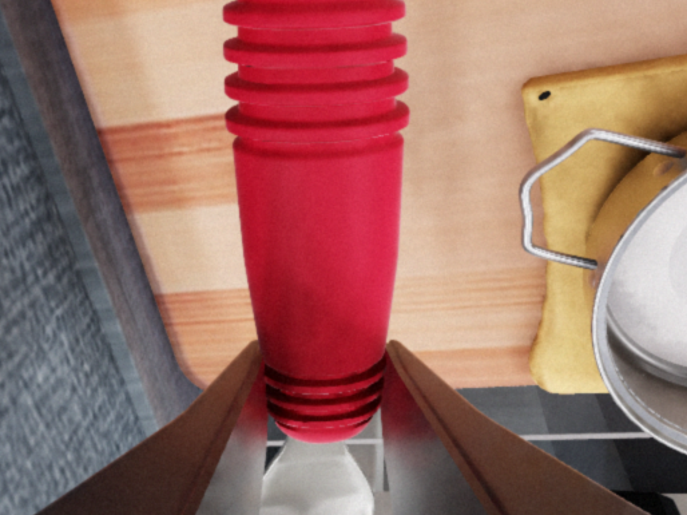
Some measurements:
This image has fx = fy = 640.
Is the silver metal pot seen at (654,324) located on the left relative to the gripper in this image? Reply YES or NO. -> NO
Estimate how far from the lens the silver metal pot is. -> 20.2 cm
